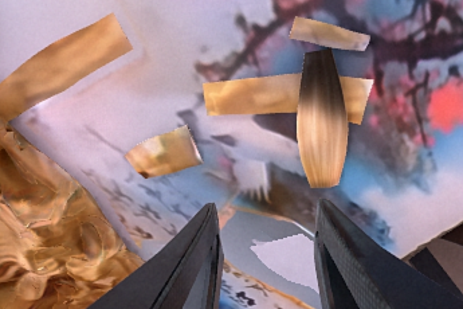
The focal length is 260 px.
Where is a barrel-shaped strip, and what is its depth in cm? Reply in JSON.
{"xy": [332, 137], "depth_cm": 16.8}
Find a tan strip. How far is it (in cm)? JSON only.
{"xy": [86, 51], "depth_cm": 15.3}
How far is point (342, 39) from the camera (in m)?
0.143
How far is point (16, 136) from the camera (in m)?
0.176
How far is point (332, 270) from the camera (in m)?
0.087
